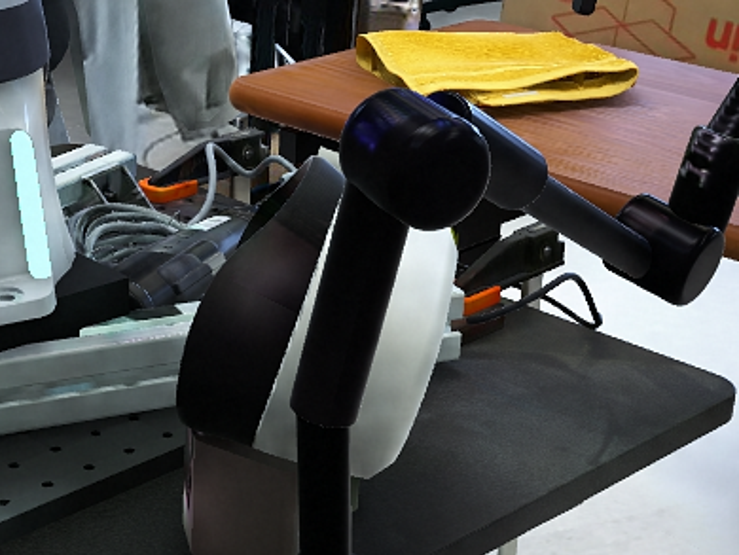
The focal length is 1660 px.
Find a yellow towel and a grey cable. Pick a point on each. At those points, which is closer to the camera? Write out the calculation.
Yellow towel: at (444, 67), depth ≈ 129.4 cm
Grey cable: at (160, 222), depth ≈ 102.5 cm
Comparison: 102.5 < 129.4
Answer: grey cable
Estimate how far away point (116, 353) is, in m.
0.82
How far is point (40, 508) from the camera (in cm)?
75.8
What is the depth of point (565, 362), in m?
0.95
